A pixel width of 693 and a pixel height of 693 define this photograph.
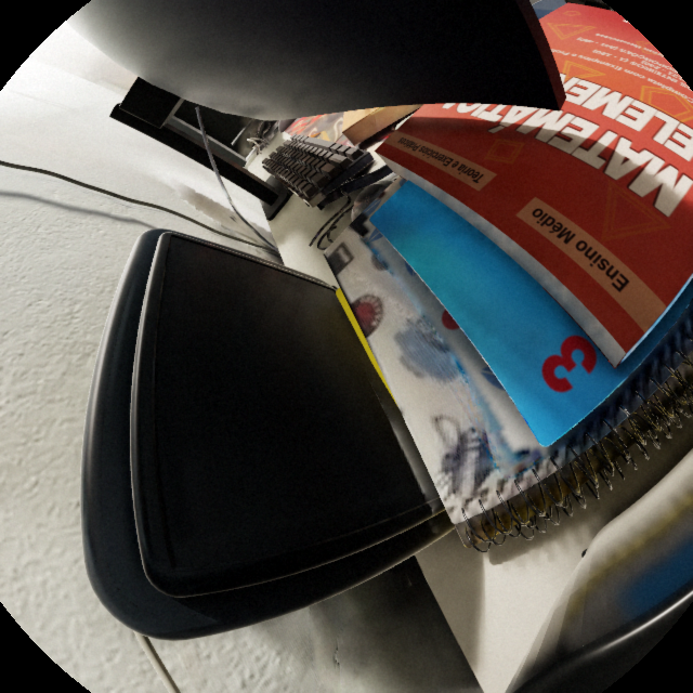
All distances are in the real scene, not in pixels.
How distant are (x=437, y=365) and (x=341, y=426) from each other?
0.05 meters

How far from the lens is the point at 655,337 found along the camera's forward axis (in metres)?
0.06

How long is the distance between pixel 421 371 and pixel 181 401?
10.8 cm

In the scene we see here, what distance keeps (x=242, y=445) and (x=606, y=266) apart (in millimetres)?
133

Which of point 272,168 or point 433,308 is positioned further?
point 272,168

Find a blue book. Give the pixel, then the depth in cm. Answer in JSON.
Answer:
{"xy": [497, 299], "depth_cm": 10.9}

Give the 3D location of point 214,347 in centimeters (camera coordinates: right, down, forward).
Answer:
(-5.6, 0.0, 11.9)

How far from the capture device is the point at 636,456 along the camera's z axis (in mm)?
99

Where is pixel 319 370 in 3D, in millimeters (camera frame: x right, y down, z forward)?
(-14, 13, 153)

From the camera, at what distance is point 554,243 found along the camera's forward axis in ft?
0.26

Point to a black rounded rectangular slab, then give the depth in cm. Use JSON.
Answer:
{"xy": [275, 406], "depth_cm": 11.6}

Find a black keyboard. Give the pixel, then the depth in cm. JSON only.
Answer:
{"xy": [292, 166], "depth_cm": 38.9}

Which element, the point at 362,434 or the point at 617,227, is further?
the point at 362,434

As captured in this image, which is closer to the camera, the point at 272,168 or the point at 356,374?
the point at 356,374

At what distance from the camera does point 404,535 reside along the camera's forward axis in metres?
0.11

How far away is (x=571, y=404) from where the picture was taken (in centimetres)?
8.1

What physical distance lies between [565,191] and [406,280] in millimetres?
100

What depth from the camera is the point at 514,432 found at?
10.5 cm

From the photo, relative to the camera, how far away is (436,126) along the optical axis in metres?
0.13

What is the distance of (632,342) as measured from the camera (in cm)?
5.5
